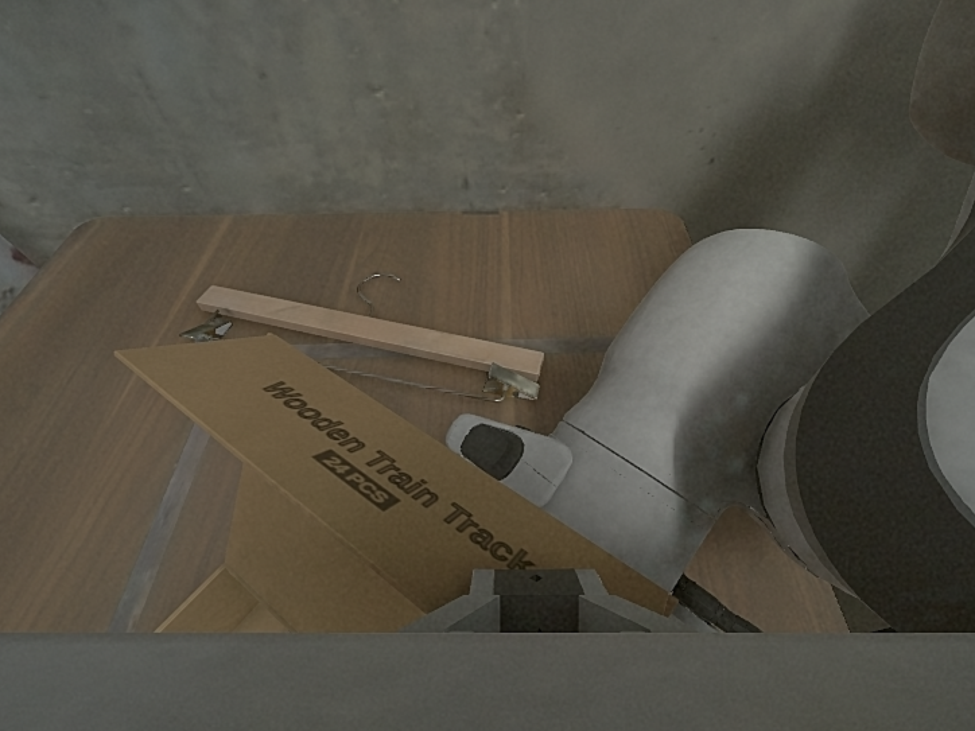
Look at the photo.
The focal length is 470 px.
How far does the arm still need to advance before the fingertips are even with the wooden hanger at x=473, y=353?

approx. 0.311m

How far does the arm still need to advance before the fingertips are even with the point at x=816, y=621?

approx. 0.198m

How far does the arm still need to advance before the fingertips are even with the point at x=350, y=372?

approx. 0.305m

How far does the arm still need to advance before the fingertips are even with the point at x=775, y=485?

approx. 0.060m

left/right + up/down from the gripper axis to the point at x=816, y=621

0.201m right, 0.102m down

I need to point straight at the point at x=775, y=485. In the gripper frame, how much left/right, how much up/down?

0.095m right, 0.015m up

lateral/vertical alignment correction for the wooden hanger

0.034m left, 0.084m up

